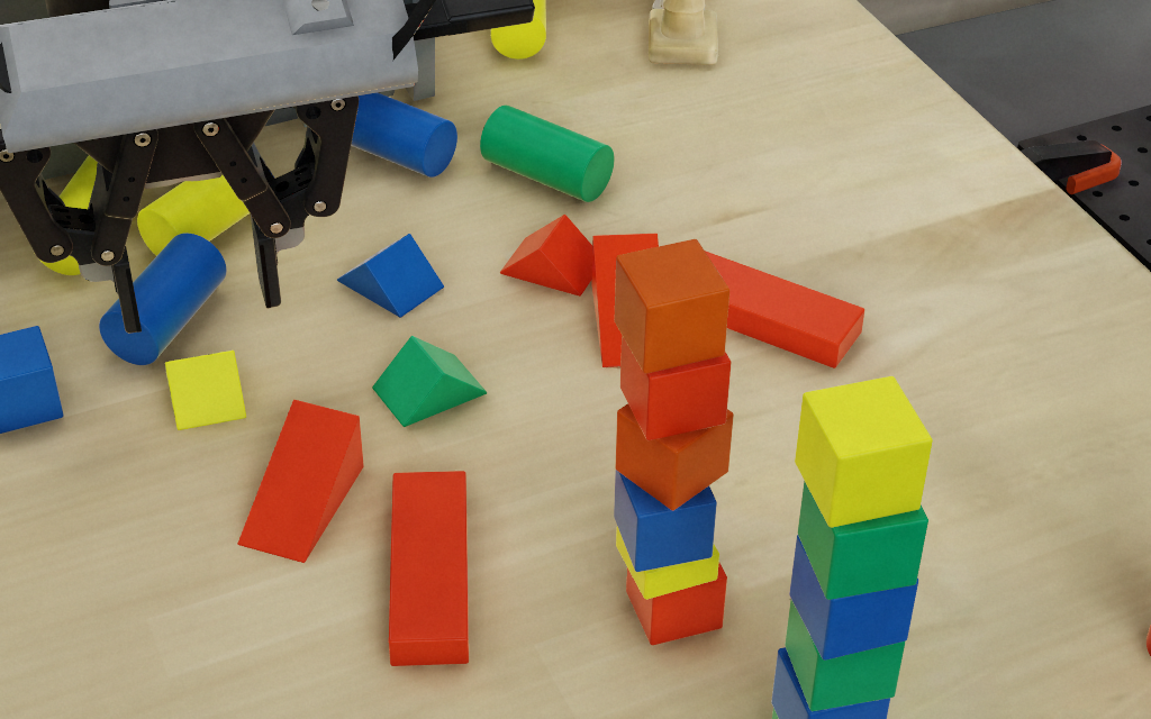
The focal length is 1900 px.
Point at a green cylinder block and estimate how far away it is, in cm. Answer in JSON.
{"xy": [586, 163], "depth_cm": 90.3}
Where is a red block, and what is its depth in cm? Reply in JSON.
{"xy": [434, 613], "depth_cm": 70.7}
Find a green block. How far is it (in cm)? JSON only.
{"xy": [449, 382], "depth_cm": 80.1}
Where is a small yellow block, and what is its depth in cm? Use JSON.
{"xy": [210, 390], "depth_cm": 80.3}
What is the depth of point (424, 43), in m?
0.961
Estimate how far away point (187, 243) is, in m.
0.849
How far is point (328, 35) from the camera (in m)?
0.608
